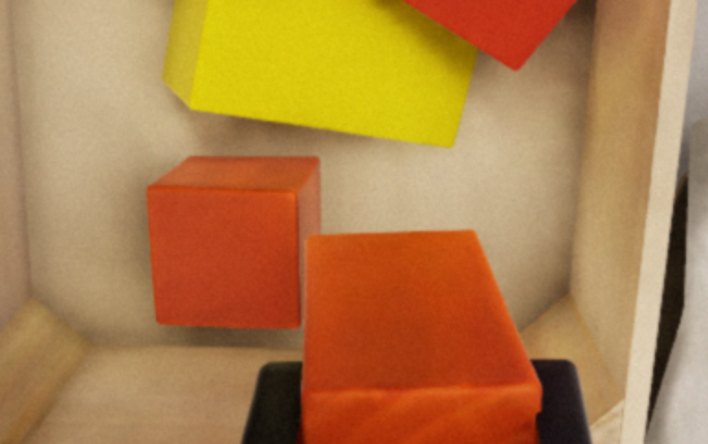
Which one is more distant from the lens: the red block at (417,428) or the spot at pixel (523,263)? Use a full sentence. Of the pair the red block at (417,428) and the spot at pixel (523,263), the one farther out is the spot at pixel (523,263).
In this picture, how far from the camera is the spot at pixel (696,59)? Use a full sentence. The estimated depth of the spot at pixel (696,59) from the camera is 23.6 centimetres.
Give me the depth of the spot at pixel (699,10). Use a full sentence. The spot at pixel (699,10) lies at roughly 23.3 centimetres from the camera.
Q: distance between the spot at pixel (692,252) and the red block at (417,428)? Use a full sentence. The spot at pixel (692,252) and the red block at (417,428) are 9.4 centimetres apart.
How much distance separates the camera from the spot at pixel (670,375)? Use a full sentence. The range from the camera to the spot at pixel (670,375) is 19.9 centimetres.
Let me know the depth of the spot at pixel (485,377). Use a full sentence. The spot at pixel (485,377) appears at a camera distance of 12.7 centimetres.
